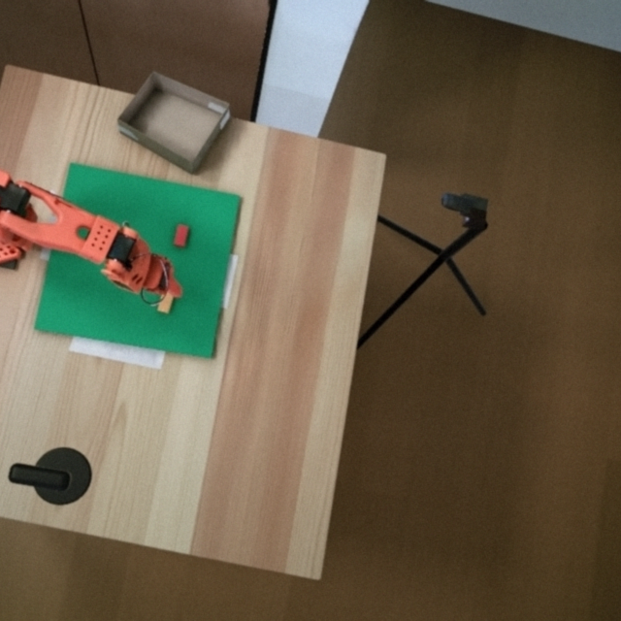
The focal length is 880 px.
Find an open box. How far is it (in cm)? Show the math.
Position in the image: (161, 128)
Endpoints: (134, 95), (213, 141)
Size in pixels = √((213 - 134)² + (141 - 95)²) = 91 px
Real size ≈ 13.1 cm
Depth = focal length · real size / size in pixels = 880 · 13.1 / 91 = 126.7 cm
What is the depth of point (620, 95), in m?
2.357
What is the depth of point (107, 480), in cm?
124.5
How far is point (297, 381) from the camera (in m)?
1.319
